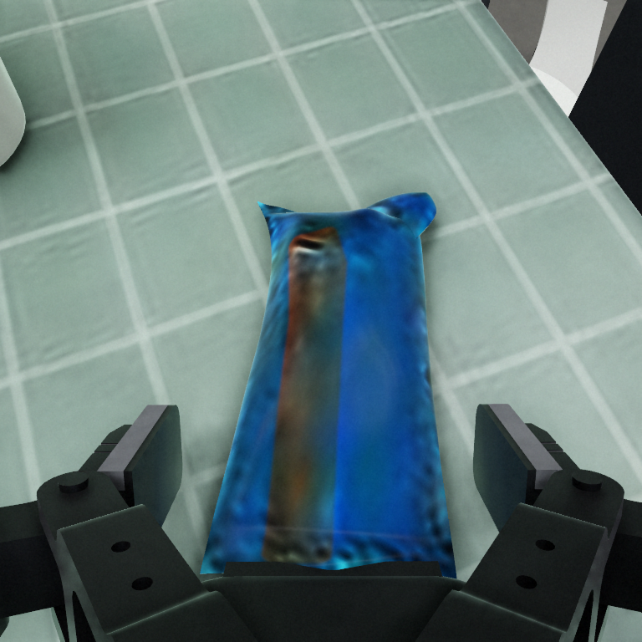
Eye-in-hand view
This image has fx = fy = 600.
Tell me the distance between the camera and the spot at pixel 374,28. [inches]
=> 9.5
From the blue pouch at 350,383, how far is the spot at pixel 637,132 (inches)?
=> 11.9
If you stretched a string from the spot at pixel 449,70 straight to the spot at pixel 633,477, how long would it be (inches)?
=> 6.2
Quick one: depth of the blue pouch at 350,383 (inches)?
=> 6.2
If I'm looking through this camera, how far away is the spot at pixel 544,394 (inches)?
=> 7.0
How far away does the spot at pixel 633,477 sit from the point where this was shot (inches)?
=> 6.6
